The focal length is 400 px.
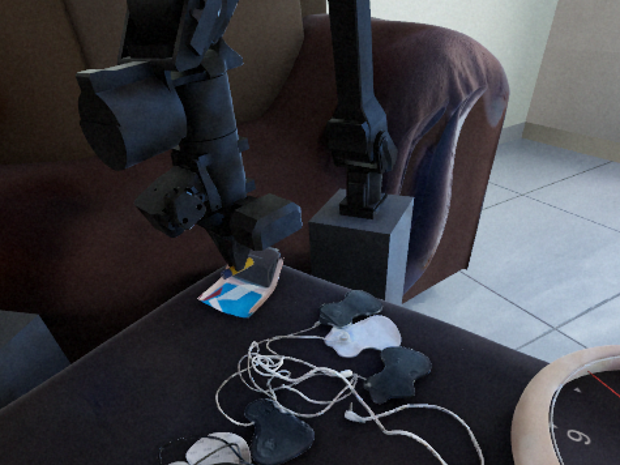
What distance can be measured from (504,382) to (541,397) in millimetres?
68

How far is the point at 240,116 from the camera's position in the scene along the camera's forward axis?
1.224 meters

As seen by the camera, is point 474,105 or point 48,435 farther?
point 474,105

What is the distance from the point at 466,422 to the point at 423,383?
2.09 inches

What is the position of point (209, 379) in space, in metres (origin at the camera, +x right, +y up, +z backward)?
(-0.106, -0.157, -0.384)

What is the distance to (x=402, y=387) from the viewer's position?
35.4cm

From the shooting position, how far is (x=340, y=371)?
386 mm

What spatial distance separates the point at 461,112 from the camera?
0.924m

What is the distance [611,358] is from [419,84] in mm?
694

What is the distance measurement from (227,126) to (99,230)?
56.5cm

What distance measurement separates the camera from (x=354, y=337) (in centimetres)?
42.4

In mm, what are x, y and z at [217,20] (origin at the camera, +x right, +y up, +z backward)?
(-73, 152, -344)

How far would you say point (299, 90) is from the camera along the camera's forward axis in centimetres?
120.0

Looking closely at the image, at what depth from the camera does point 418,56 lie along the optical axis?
0.944 meters

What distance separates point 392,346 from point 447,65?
2.273ft

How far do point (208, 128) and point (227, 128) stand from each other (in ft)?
0.063

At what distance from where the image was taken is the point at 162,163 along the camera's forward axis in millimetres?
1065

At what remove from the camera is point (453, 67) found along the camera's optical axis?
91.2 cm

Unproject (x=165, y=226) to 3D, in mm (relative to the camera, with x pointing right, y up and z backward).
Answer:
(-135, -1, -369)
